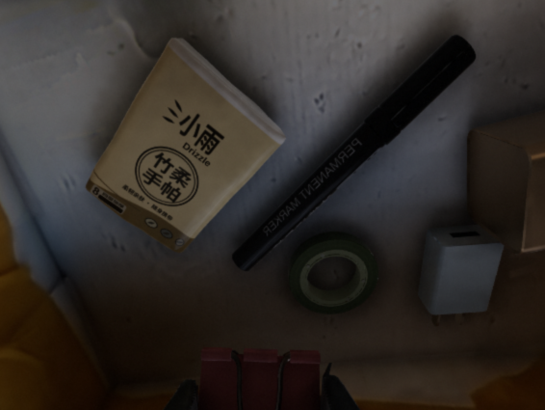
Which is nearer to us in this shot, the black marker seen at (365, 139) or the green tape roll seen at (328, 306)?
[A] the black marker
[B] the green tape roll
[A]
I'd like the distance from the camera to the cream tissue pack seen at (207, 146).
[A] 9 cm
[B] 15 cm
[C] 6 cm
[B]
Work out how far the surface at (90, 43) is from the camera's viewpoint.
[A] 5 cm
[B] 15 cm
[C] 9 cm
[B]
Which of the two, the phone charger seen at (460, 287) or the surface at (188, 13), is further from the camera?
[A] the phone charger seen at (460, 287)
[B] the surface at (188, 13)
[A]
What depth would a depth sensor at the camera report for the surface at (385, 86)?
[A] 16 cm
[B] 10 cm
[A]
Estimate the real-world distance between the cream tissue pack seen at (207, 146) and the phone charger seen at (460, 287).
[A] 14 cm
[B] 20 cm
[A]
